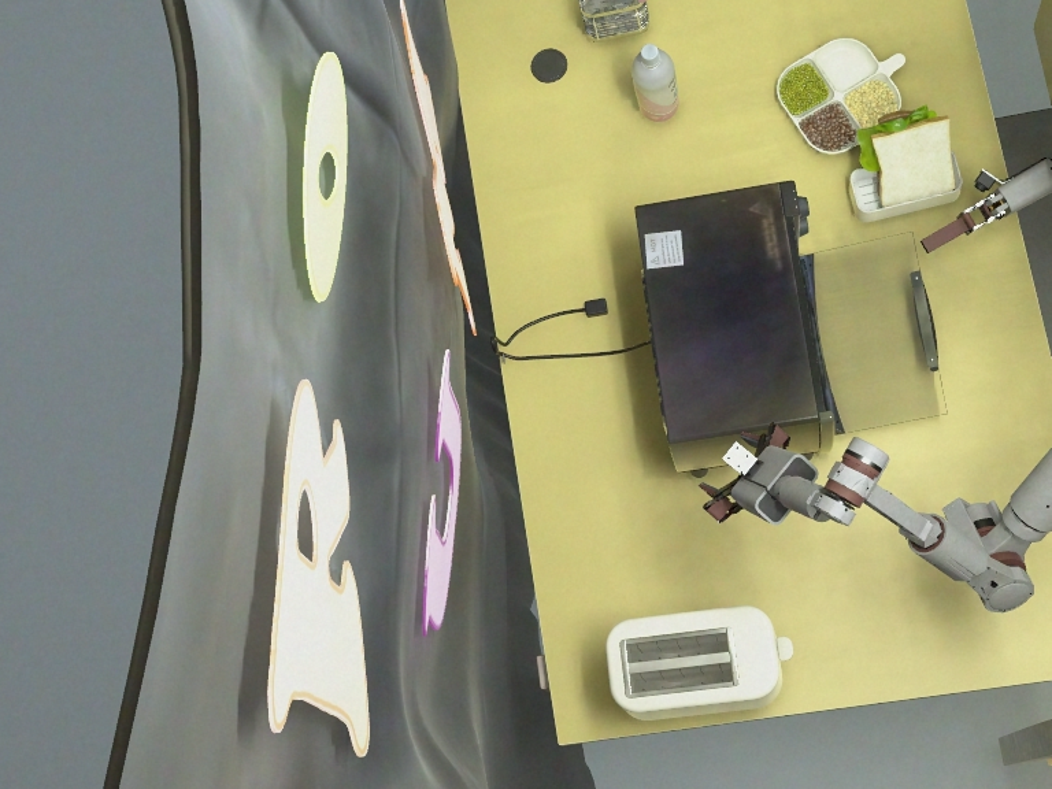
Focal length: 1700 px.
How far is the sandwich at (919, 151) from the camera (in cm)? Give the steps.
Actual size ≈ 13.0 cm
Edges: (863, 165), (950, 144)
Apparent size = √((950 − 863)² + (165 − 144)²) = 89 px
Distance = focal length × actual size / apparent size = 1700 × 13.0 / 89 = 248.3 cm
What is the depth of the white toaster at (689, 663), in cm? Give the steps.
Actual size ≈ 25.4 cm
Edges: (608, 673), (792, 651)
Apparent size = √((792 − 608)² + (673 − 651)²) = 185 px
Distance = focal length × actual size / apparent size = 1700 × 25.4 / 185 = 233.4 cm
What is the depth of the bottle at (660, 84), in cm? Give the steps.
Actual size ≈ 6.5 cm
Edges: (634, 90), (676, 81)
Apparent size = √((676 − 634)² + (90 − 81)²) = 43 px
Distance = focal length × actual size / apparent size = 1700 × 6.5 / 43 = 257.0 cm
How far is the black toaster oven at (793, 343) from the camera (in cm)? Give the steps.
Actual size ≈ 39.3 cm
Edges: (767, 183), (812, 456)
Apparent size = √((812 − 767)² + (456 − 183)²) = 277 px
Distance = focal length × actual size / apparent size = 1700 × 39.3 / 277 = 241.2 cm
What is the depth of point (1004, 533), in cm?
211.1
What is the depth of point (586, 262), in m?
2.639
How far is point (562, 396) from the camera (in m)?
2.594
